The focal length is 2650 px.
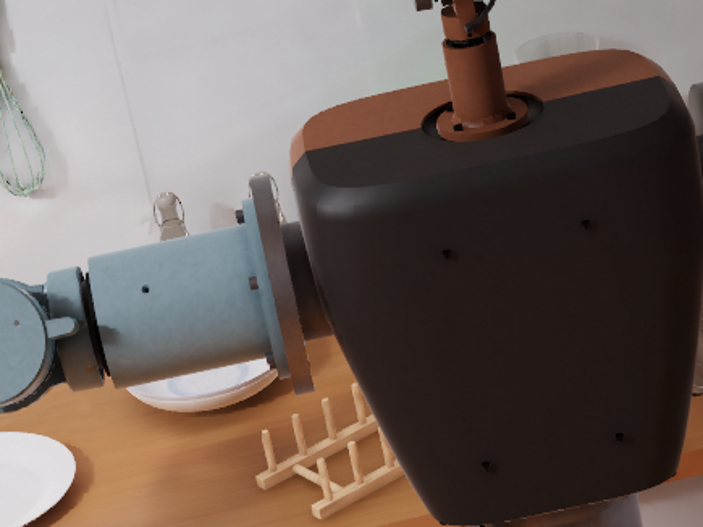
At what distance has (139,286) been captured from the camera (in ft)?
6.39

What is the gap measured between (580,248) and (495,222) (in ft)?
0.22

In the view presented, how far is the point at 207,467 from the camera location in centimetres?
290.5

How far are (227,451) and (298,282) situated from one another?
39.46 inches

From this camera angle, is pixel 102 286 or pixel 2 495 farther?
pixel 2 495

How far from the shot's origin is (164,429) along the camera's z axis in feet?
9.87

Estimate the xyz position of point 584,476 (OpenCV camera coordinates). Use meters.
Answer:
(0.173, 0.158, 1.980)

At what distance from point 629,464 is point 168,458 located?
104.6 cm

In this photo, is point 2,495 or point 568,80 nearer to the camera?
point 568,80

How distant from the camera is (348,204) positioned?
1.88m

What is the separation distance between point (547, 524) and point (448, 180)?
0.985 feet

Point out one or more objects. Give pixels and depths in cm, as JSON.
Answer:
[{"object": "swing top bottle", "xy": [172, 220], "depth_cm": 323.3}, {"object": "light wooden dish rack", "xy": [369, 484], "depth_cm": 278.4}]

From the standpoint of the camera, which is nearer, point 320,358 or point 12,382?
point 12,382

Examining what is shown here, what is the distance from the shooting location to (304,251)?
1958 millimetres

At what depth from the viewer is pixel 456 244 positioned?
188.9 centimetres

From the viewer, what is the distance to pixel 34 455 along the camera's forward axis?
298.0cm

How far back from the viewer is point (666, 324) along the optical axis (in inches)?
76.34

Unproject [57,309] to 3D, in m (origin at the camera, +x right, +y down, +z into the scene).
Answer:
(-0.217, 0.034, 1.950)
